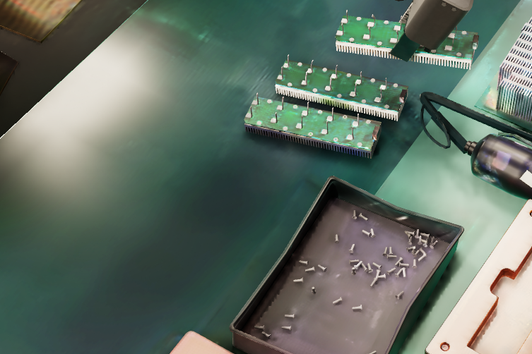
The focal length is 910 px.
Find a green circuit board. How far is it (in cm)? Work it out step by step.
Position in the image: (355, 37)
Edge pixels: (366, 54), (372, 14)
Apparent span = √((372 − 366)² + (54 − 14)²) = 40 px
Real span ≈ 4.8 cm
Distance = focal length × real span ÷ apparent span = 910 × 4.8 ÷ 40 = 109.2 cm
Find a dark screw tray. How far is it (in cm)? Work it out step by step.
Position in the image: (388, 328)
Edge pixels: (284, 250), (413, 323)
Apparent span = √((413 − 284)² + (323 − 250)²) = 148 px
Real span ≈ 16.1 cm
Distance = focal length × real span ÷ apparent span = 910 × 16.1 ÷ 148 = 99.0 cm
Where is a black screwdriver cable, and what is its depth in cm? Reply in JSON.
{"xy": [434, 97], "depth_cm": 110.2}
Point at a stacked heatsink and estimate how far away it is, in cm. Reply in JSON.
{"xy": [529, 81], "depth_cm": 111.1}
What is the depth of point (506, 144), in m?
1.040
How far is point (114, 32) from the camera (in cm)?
124.4
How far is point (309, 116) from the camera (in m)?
1.122
